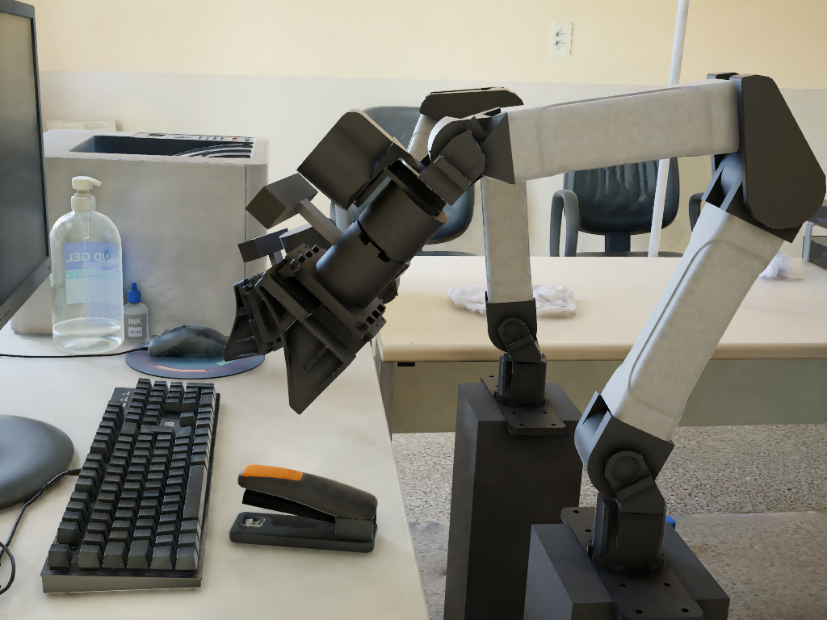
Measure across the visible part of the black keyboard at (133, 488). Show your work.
Actual span ≈ 12.5 cm
Endpoints: (76, 483), (210, 496)
Span in pixels = √((210 − 76)² + (496 − 483)²) = 135 px
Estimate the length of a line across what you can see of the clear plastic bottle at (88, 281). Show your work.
Actual span ≈ 9.7 cm
Endpoints: (50, 283), (122, 281)
Span in pixels = √((122 − 50)² + (283 − 281)²) = 72 px
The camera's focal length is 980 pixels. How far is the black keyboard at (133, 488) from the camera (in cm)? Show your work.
Depth = focal length × actual span / span in pixels = 980 × 12.5 / 135 = 90.7 cm
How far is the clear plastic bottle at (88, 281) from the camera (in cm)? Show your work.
Depth = focal length × actual span / span in pixels = 980 × 9.7 / 72 = 132.0 cm
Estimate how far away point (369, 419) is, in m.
1.201
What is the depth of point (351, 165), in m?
0.779
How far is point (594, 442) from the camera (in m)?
0.843
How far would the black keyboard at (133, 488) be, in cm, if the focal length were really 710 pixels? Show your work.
Depth = focal length × actual span / span in pixels = 710 × 12.5 / 135 = 65.7 cm
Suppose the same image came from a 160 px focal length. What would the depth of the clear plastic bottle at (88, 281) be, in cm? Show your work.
Depth = focal length × actual span / span in pixels = 160 × 9.7 / 72 = 21.6 cm
